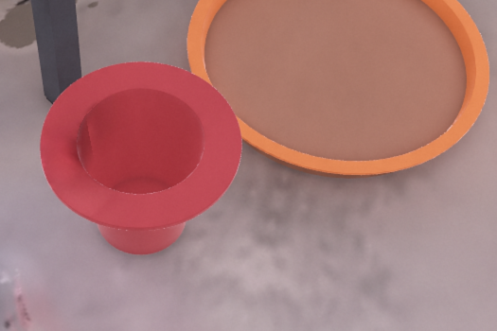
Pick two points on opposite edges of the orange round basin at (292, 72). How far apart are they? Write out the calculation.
Physical span ~ 46.1 cm
Edge pixels: (188, 61), (488, 61)
Span in the image = 488 - 188 = 300 px
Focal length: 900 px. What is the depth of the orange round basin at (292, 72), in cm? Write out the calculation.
Distance from the camera = focal length * physical span / span in the image = 900 * 46.1 / 300 = 138.3 cm
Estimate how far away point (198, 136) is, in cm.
115.0
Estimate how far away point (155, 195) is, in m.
1.06
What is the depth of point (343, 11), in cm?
147.5
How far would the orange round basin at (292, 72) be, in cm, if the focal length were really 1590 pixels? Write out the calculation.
Distance from the camera = focal length * physical span / span in the image = 1590 * 46.1 / 300 = 244.3 cm
